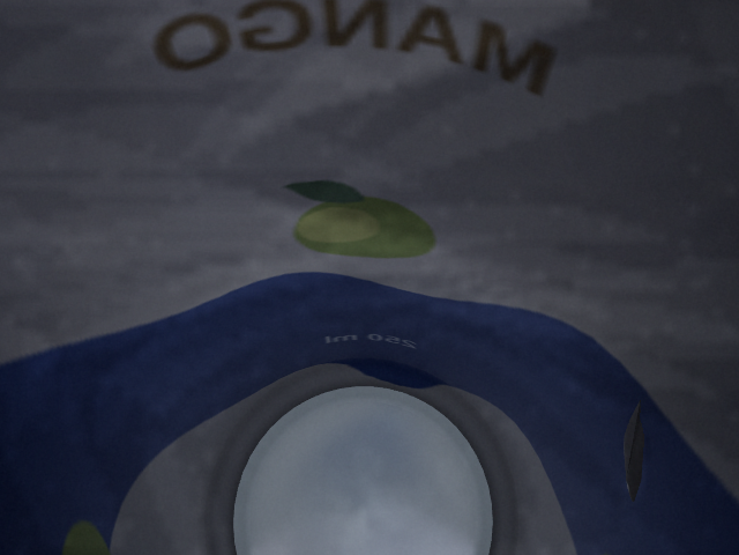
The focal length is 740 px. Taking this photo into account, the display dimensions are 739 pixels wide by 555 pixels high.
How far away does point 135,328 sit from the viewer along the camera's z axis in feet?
0.254

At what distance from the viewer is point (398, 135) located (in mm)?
64

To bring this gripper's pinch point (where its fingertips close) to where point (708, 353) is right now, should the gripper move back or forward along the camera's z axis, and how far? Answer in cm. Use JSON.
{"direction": "back", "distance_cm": 2.0}

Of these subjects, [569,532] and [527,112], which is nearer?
[527,112]

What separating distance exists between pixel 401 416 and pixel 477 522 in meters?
0.023

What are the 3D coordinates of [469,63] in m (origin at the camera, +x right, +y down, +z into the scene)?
(0.007, -0.015, 0.052)

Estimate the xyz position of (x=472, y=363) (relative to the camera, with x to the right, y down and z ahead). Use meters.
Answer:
(0.016, 0.013, 0.113)

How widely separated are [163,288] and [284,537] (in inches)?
2.66

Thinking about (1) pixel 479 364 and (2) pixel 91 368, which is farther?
(1) pixel 479 364

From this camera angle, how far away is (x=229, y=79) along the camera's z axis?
0.055m

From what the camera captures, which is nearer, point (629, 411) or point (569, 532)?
point (629, 411)

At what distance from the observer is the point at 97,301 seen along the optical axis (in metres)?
0.068

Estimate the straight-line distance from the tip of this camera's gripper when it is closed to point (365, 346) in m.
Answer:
0.057

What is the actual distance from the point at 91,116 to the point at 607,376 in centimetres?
5.1

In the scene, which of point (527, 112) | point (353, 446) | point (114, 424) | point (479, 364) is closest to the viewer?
point (527, 112)

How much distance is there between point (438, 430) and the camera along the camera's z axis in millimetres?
138

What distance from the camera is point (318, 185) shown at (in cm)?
7.3

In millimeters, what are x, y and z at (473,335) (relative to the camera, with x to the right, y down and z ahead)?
(15, 8, 102)

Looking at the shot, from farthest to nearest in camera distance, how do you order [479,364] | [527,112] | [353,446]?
[353,446], [479,364], [527,112]

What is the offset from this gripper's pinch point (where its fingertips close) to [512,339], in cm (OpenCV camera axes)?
(2.1, 0.0, 2.1)

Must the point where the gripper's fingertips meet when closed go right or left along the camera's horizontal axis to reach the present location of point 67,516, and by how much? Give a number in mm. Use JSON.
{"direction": "left", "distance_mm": 26}

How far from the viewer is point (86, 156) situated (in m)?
0.054

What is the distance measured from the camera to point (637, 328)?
2.39 inches

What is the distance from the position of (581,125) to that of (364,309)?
6.2cm

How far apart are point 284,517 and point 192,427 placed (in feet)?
0.100

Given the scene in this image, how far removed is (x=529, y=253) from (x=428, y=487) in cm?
7.0

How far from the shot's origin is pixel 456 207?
7.3 cm
